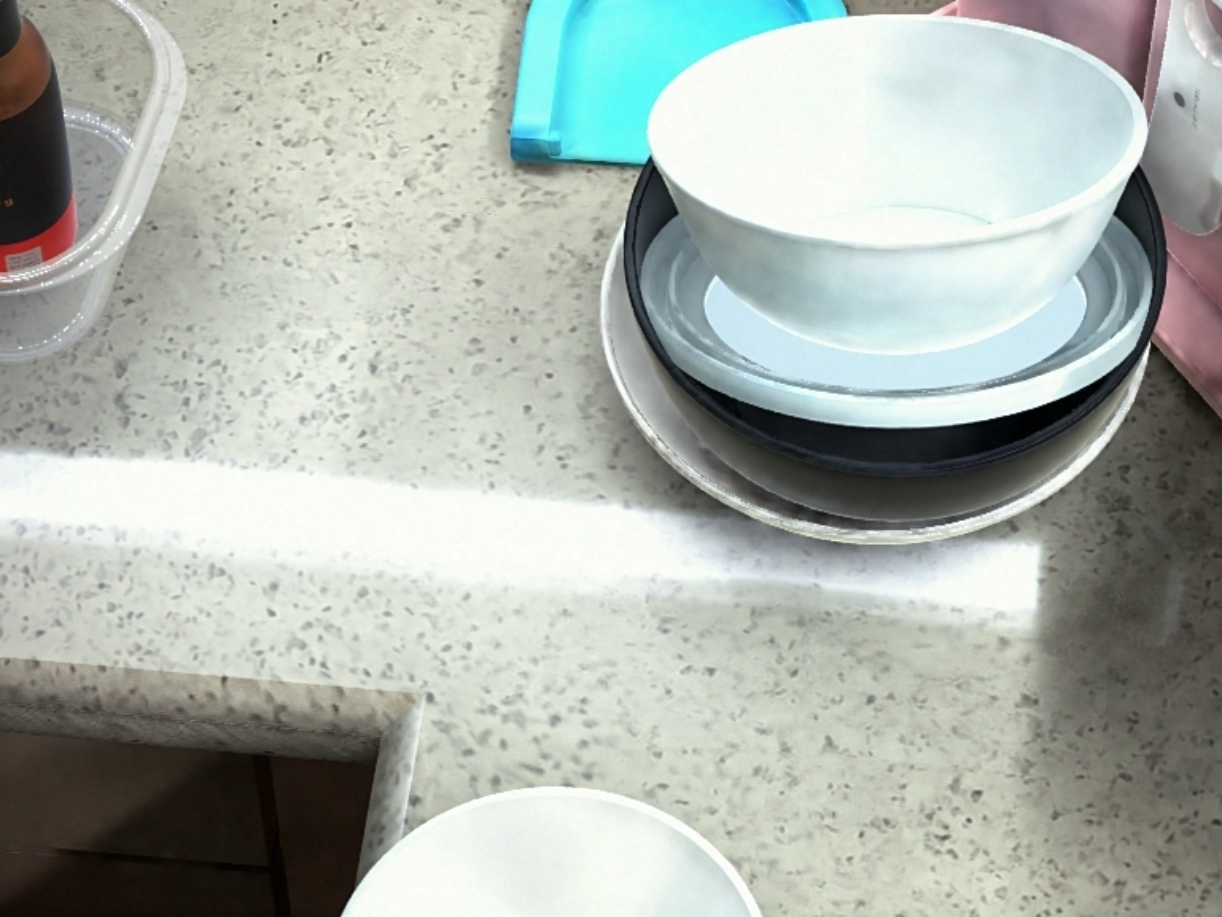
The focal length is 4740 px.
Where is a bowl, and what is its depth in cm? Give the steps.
Pixel: (845, 142)
Endpoints: (667, 184), (1124, 184)
Span in the image = 1124 − 667 = 457 px
Actual span ≈ 13.7 cm
Distance = focal length × actual span ÷ span in the image = 4740 × 13.7 ÷ 457 = 142.1 cm
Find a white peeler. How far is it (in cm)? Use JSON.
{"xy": [1210, 120], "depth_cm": 145.4}
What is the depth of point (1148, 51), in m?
1.510
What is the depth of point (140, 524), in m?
1.503
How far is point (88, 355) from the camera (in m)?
1.540
